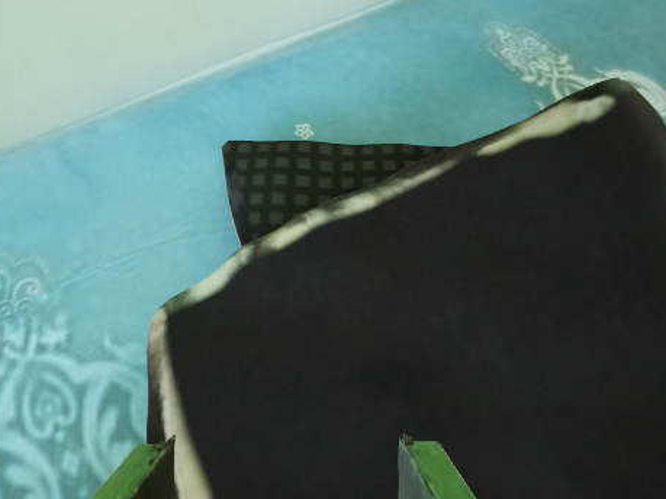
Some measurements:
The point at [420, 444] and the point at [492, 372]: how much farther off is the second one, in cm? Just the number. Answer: 8.1
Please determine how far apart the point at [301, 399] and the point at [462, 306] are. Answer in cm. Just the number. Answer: 9.0
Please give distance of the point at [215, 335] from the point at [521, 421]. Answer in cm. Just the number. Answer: 14.3
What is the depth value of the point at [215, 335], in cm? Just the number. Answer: 13.6
